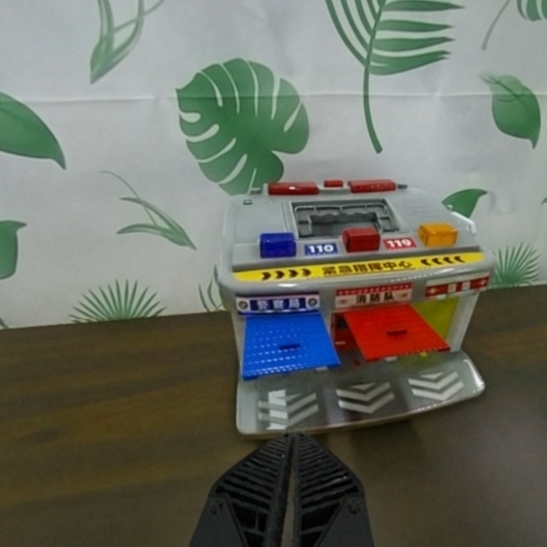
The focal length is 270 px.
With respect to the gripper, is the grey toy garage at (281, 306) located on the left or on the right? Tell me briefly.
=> It's left for the grey toy garage.
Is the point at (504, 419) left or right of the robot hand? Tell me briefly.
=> right
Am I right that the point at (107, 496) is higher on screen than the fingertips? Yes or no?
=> No.
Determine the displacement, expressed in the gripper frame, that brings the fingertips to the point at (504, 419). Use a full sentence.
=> It's 18.0 cm right, 4.6 cm down and 8.7 cm forward in the gripper's frame.
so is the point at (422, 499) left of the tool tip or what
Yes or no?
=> No.
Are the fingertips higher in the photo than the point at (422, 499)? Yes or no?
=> Yes.
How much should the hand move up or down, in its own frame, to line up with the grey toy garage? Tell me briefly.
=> Go 6.3 cm up.
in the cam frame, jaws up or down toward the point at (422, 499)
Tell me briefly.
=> Move the hand down.
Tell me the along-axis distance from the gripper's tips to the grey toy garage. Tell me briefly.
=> 4.7 cm ahead.
